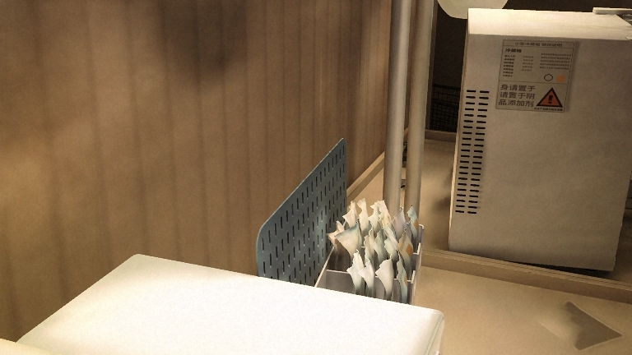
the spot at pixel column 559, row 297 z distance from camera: 1289mm
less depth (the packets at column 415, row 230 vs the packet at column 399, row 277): The packet
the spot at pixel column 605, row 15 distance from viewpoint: 1516mm
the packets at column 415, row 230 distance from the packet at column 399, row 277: 131mm
